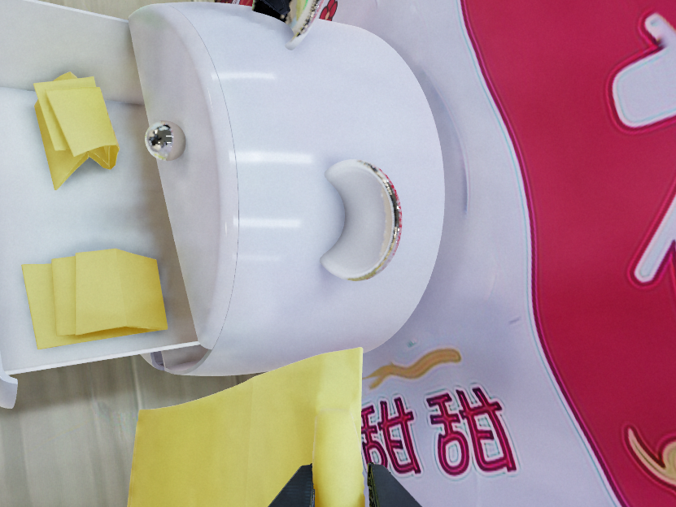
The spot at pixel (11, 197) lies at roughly thirty-two centimetres from the camera.
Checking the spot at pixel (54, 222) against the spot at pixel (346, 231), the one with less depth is the spot at pixel (346, 231).
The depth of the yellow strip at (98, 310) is thirty-one centimetres.
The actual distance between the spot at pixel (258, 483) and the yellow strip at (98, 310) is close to twenty-one centimetres.
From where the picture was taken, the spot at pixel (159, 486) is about nineteen centimetres away.
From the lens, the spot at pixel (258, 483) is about thirteen centimetres away.
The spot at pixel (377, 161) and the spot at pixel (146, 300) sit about seventeen centimetres from each other.
